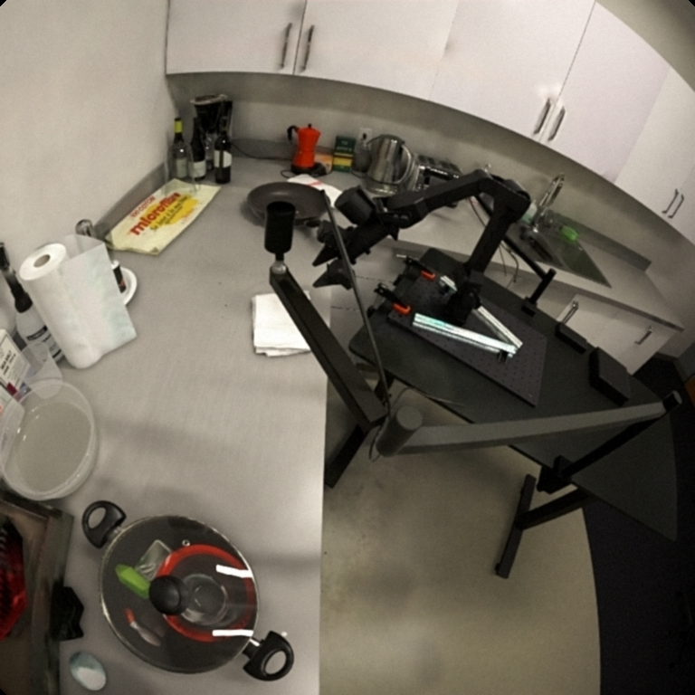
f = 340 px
Which has the larger distance to the camera, the clear plastic container at column 49, row 441 or the printed cloth at column 171, row 217? Answer: the printed cloth
What is the distance between the camera and the red moka pot at column 309, row 143? Answer: around 131.1 centimetres
What's the camera depth reading for the paper towel roll at column 90, row 299? Answer: around 55.1 centimetres
Report the point-to-point distance between the clear plastic container at column 49, row 441 and the point at column 394, row 80. Answer: around 153.7 centimetres
What is the depth value of the point at column 169, row 608? Answer: around 29.1 centimetres
